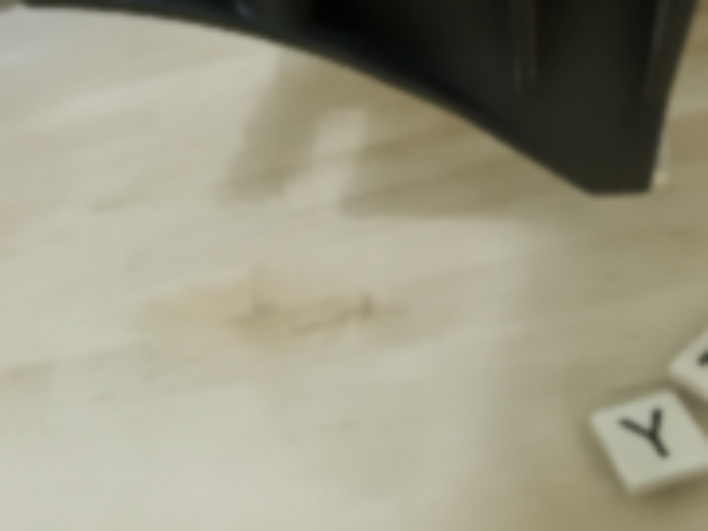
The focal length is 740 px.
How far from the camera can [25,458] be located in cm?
19.0

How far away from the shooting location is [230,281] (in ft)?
0.739

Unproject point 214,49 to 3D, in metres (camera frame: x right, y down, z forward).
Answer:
(-0.065, -0.099, 0.344)

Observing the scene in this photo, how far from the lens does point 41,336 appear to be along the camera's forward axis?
0.224 meters

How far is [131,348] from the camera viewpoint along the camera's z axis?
212mm

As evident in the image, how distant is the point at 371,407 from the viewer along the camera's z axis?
0.181 meters

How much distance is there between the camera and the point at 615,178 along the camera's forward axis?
0.493 feet

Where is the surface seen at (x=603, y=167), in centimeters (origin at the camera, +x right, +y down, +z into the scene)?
(4.8, -1.9, 14.7)

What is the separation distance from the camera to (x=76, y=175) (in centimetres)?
28.8

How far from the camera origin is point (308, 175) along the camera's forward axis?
25.7cm

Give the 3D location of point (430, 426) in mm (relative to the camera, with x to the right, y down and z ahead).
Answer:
(18, 38, 174)

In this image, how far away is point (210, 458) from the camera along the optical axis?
17.9 centimetres
